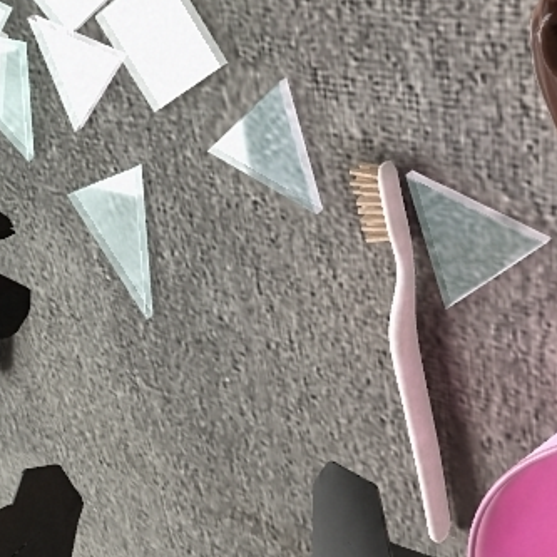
As the crow flies, the glass square located at x=158, y=24 to the clear glass triangle located at x=119, y=238 is 12cm.
From the viewpoint of this photo, the point at x=101, y=305 is 62cm away.
Of the point at x=209, y=435 and the glass square located at x=158, y=24, the shallower in depth is the glass square located at x=158, y=24.
Measured from the camera, the point at x=84, y=511 sits behind the pale pink toothbrush located at x=413, y=393 by 25cm.
The z-distance from the camera to the clear glass triangle located at x=119, y=238 is 57cm.
In this image, the depth of the point at x=276, y=465 is roughly 59cm.
The depth of the point at x=96, y=343 exceeds that of the point at x=397, y=517 by 8cm.
Relative to the camera, the point at x=415, y=546 sits at a depth of 55cm.
